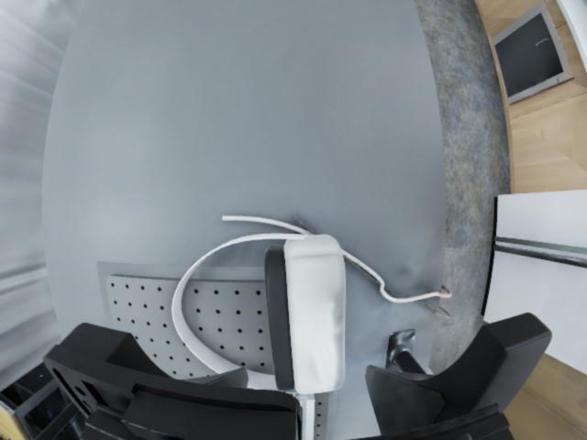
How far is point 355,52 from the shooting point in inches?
11.74

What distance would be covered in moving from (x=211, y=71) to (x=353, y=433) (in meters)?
0.591

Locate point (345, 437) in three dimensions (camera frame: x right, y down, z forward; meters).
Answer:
(0.088, 0.368, 0.326)

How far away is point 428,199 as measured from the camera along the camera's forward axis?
0.312m

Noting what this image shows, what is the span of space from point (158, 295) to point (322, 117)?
302mm

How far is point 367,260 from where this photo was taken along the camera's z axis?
0.312 metres

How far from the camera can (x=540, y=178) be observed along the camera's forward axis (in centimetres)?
103.7

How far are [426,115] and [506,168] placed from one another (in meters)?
1.695

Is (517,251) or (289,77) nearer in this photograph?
(289,77)

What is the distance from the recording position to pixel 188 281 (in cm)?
29.0

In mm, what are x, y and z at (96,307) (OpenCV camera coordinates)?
(-296, 132, 298)

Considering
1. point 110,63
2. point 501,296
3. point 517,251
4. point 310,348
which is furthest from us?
point 501,296

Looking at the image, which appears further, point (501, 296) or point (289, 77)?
point (501, 296)

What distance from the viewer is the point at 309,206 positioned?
1.001 ft

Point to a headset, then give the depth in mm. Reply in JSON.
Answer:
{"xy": [313, 283], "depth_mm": 216}

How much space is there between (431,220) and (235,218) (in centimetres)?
25.1

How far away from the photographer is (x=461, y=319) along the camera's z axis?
1386mm

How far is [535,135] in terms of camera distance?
3.427 feet
